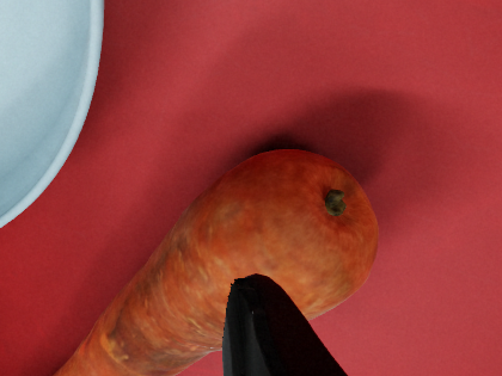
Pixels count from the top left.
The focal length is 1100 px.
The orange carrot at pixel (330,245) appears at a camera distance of 213 mm.
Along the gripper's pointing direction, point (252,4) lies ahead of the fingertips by 93 mm.
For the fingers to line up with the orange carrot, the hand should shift 46 mm to the right.
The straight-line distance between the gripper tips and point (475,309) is 141 mm.
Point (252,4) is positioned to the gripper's right.
